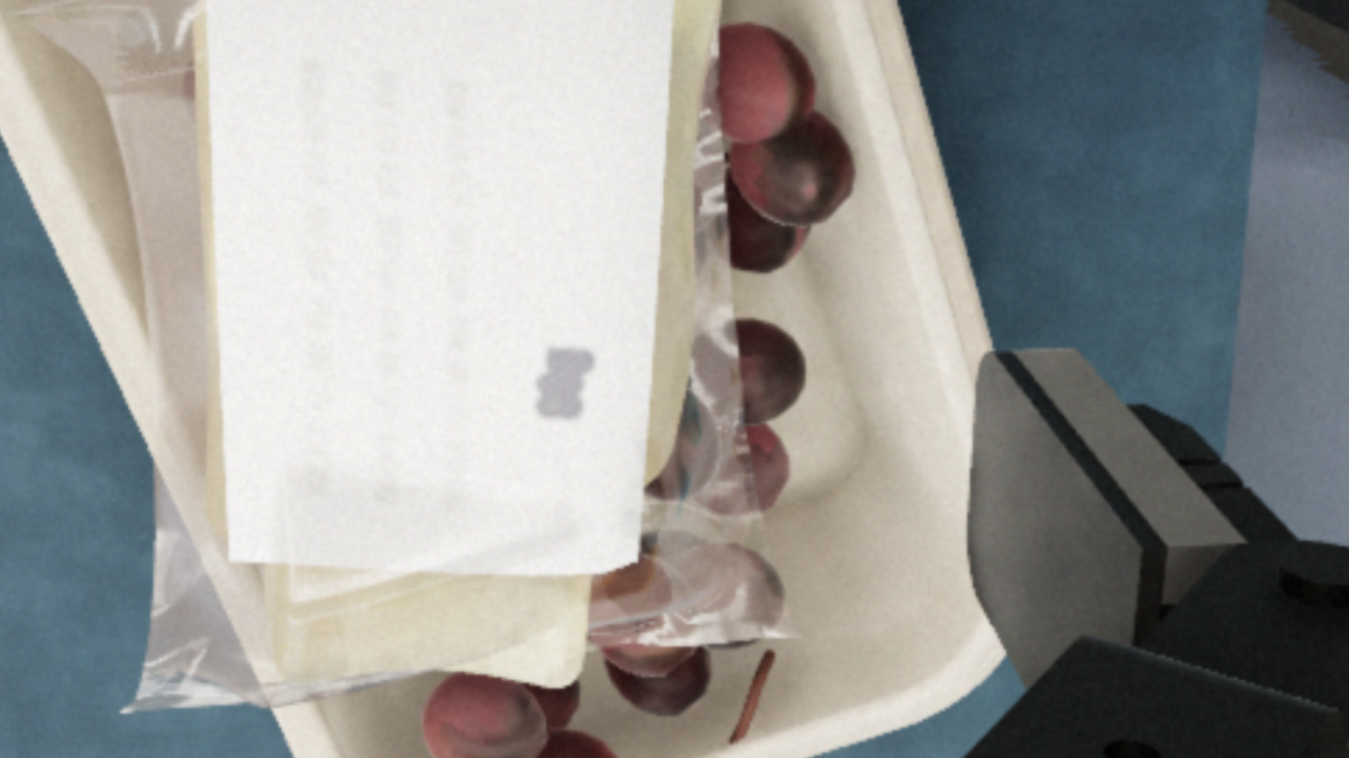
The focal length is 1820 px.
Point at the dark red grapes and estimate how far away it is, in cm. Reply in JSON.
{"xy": [770, 129], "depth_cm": 26.1}
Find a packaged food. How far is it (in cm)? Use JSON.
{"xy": [530, 480], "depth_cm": 23.3}
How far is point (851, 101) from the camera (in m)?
0.261
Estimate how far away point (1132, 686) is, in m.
0.086
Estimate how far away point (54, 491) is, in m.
0.339
